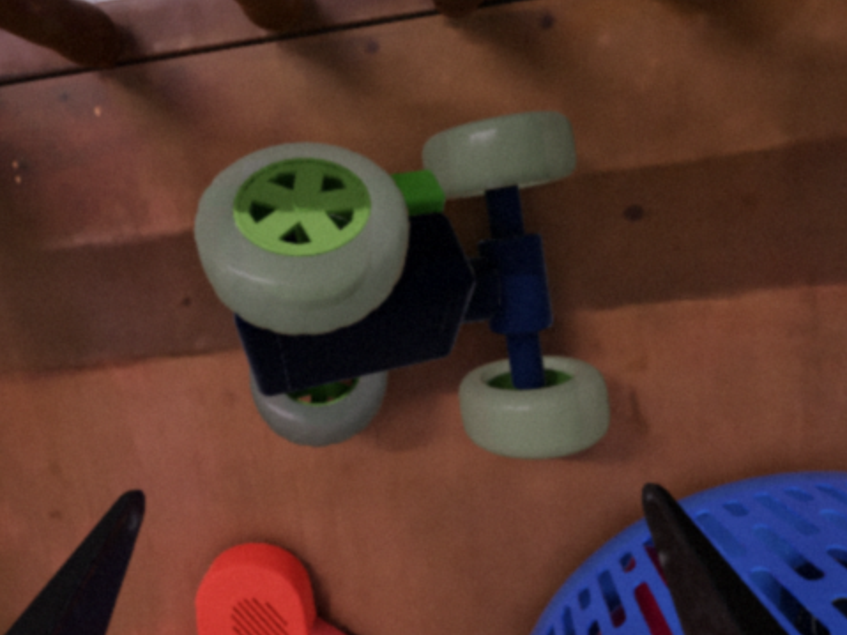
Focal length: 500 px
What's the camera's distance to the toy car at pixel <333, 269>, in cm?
15.1cm

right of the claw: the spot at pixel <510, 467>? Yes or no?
yes

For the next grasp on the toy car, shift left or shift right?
left

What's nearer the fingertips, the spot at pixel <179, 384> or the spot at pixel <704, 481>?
the spot at pixel <179, 384>

